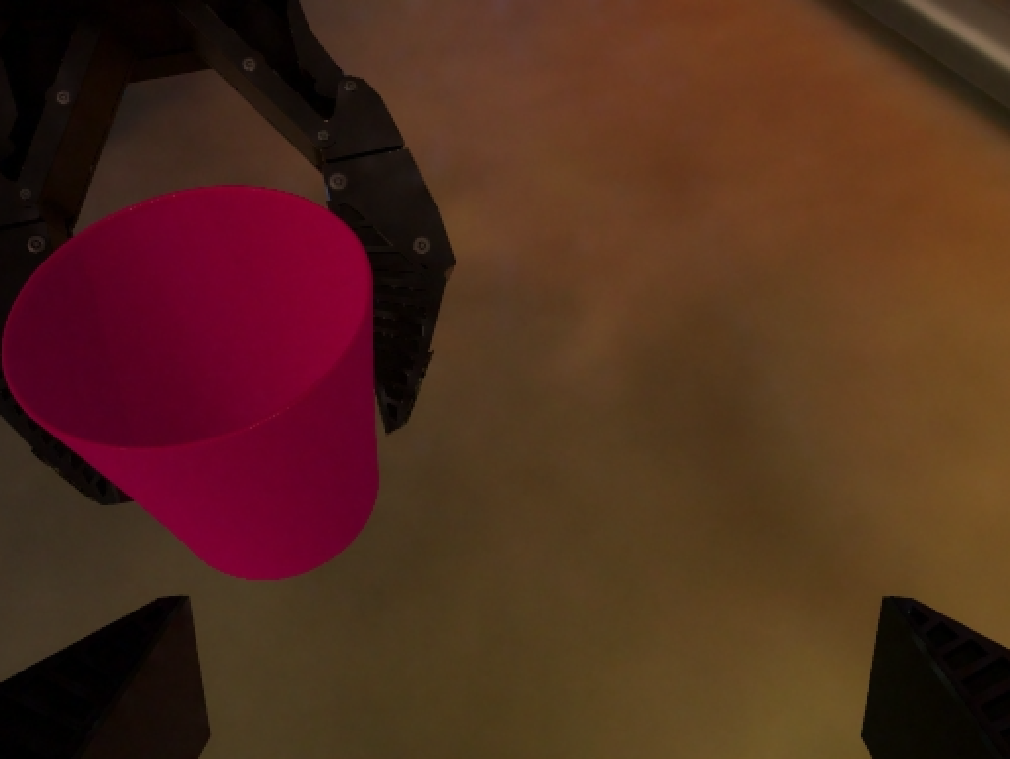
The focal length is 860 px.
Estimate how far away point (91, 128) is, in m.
0.235
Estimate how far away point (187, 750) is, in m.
0.133
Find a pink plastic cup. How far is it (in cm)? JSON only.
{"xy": [201, 352], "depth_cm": 24.5}
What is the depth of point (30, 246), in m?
0.217
